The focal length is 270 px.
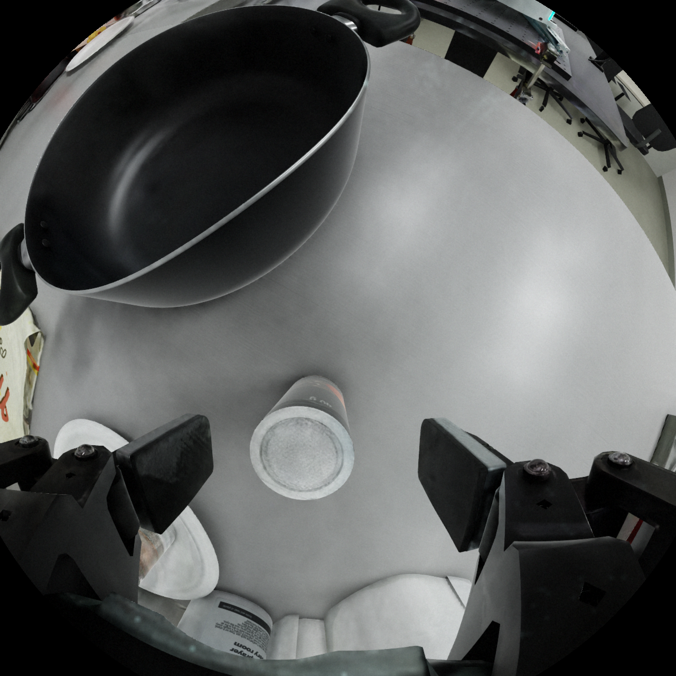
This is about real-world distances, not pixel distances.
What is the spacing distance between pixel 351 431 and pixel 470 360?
0.342ft

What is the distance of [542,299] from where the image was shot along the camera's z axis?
0.627 ft

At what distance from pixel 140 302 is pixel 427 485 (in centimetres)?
15.1

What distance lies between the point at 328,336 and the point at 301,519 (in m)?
0.15

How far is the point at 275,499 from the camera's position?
18.4cm

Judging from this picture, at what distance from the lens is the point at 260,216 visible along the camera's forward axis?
3.62 inches

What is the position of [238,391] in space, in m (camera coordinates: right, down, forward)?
(-0.072, 0.039, 0.185)

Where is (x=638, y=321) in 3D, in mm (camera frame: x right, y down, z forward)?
(397, -21, 196)

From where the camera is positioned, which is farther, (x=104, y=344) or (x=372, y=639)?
(x=104, y=344)

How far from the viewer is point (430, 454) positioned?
2.61 inches

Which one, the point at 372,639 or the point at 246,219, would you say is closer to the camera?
the point at 246,219

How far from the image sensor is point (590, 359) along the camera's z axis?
19.2cm

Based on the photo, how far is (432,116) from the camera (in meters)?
0.19

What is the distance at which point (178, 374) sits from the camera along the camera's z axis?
0.18 meters

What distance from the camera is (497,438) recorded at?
0.19m

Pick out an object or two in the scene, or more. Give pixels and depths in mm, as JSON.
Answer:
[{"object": "small spice jar", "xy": [334, 398], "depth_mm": 130}, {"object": "black pot", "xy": [201, 143], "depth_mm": 183}]

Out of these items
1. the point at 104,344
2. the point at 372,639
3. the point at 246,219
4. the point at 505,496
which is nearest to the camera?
the point at 505,496

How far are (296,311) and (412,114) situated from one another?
0.22 meters
